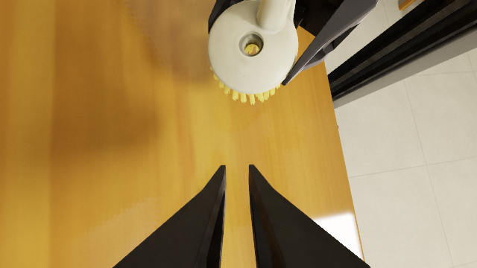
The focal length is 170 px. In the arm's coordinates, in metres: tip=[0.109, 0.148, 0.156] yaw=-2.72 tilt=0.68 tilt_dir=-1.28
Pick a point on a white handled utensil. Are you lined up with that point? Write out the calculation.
White handled utensil: at (240, 20)
Spot straight below the gripper: (227, 165)
Error right in the picture ≈ 0.002 m
Error up in the picture ≈ 0.102 m
Picture right, in the arm's axes = (cos(yaw), sin(yaw)) = (cos(-2.72), sin(-2.72)) = (-0.912, -0.409)
Picture up, in the arm's axes = (-sin(yaw), cos(yaw)) = (0.409, -0.912)
Move = error right × picture right + error up × picture up = 0.002 × (-0.912, -0.409) + 0.102 × (0.409, -0.912) = (0.040, -0.094) m
Target = tip + move = (0.109, 0.148) + (0.040, -0.094) = (0.149, 0.054) m
Length of the move = √(0.040² + (-0.094)²) = 0.102 m
Lined up (within 0.02 m)? 0.102 ≥ 0.02, so no
